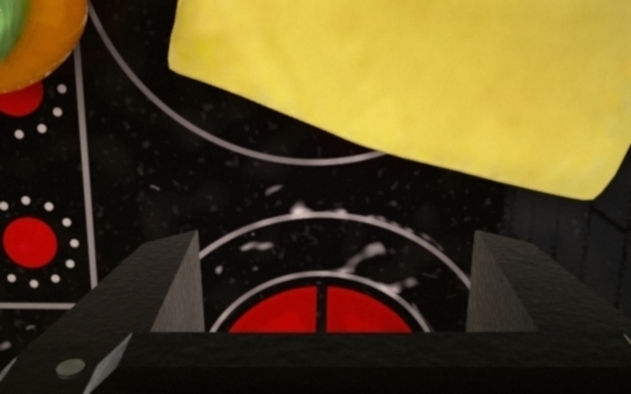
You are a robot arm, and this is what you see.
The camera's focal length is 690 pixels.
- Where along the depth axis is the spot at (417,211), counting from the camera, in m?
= 0.170
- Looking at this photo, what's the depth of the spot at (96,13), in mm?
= 156
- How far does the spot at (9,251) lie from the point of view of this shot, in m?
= 0.171
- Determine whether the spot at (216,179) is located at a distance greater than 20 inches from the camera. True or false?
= False.
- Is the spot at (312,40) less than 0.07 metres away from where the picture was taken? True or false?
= False.
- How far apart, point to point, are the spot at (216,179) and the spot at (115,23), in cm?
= 4.2
